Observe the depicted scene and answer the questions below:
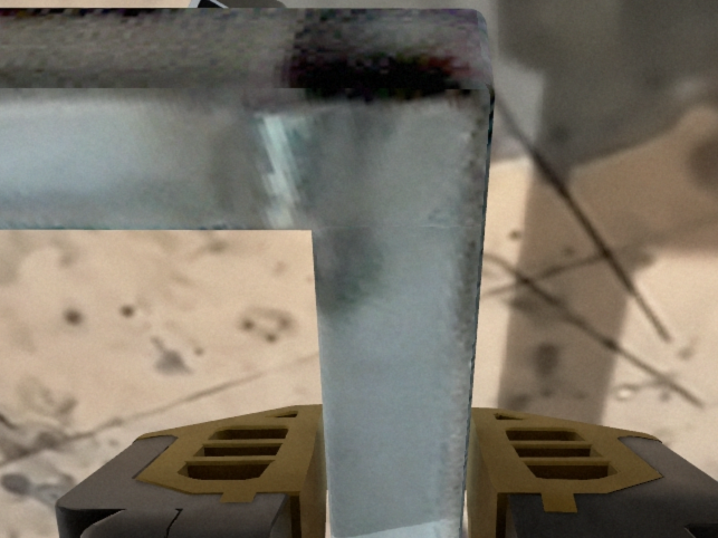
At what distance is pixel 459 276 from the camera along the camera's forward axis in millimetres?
136

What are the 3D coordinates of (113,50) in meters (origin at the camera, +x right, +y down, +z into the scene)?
(-0.028, -0.025, 0.124)

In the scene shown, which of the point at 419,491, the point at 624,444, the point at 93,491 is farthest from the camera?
the point at 419,491

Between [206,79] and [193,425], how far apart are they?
61 mm

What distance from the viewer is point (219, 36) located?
127 mm

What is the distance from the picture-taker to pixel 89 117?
12.2 centimetres

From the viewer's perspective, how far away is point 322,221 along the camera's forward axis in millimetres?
131

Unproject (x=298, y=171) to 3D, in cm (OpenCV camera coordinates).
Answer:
(-0.7, -1.1, 12.6)

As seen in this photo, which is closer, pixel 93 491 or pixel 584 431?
pixel 93 491

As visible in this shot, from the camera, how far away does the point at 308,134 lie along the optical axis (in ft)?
0.401

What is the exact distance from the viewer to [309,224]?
13.1 cm

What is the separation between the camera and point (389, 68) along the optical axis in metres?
0.121

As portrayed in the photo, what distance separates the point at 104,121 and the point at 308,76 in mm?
24

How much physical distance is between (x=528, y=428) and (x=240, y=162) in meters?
0.062

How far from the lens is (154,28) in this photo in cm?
12.8

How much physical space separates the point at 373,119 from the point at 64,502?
0.054 metres

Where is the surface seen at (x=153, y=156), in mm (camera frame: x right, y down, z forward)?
(-24, -13, 125)

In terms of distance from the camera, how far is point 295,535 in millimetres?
122

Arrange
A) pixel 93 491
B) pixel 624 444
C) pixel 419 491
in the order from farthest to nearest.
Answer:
pixel 419 491 → pixel 624 444 → pixel 93 491

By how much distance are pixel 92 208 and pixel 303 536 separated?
46mm

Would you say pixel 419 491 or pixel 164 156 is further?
pixel 419 491

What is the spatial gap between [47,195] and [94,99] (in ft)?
0.052

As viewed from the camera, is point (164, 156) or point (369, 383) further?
point (369, 383)
